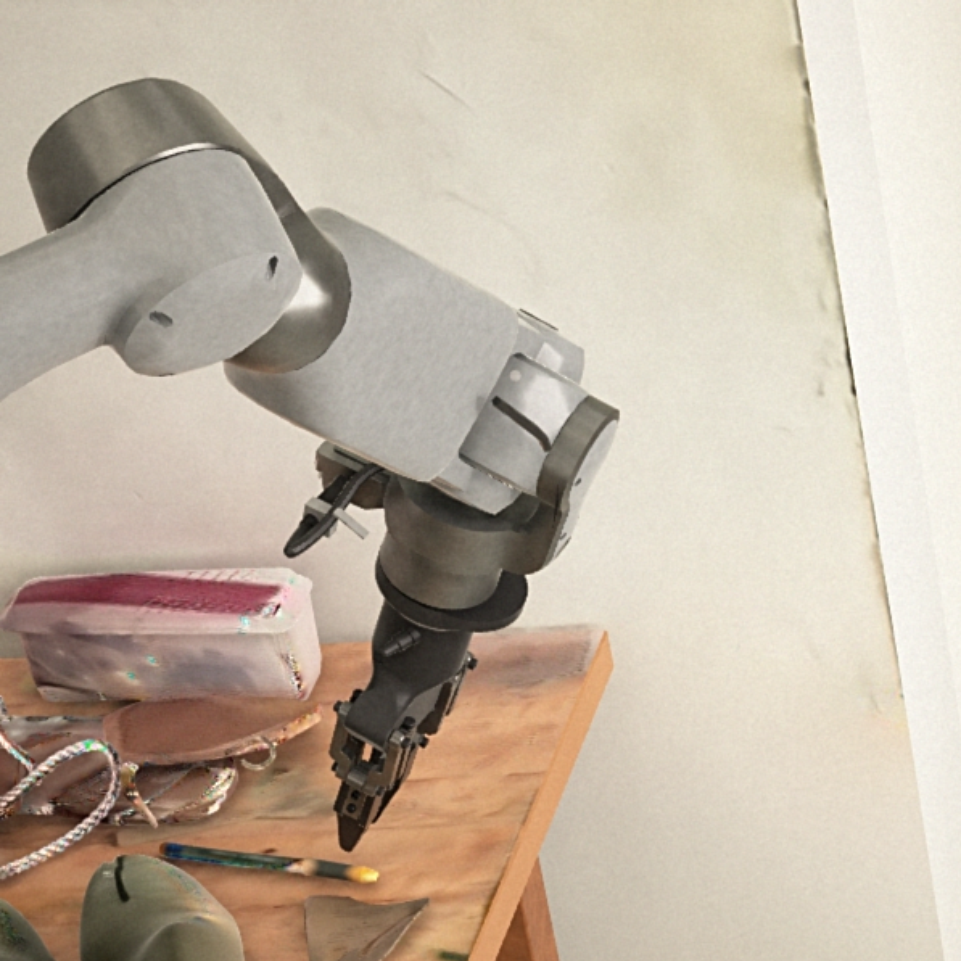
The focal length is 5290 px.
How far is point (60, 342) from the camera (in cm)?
224.3
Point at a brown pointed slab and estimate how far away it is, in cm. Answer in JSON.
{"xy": [177, 736], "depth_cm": 295.6}
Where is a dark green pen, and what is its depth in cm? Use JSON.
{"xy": [245, 862], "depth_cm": 286.2}
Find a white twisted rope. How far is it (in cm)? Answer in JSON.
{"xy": [100, 810], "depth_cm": 291.1}
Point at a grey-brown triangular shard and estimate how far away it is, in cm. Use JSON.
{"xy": [364, 928], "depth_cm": 279.4}
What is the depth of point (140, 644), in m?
3.01
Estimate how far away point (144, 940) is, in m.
2.74
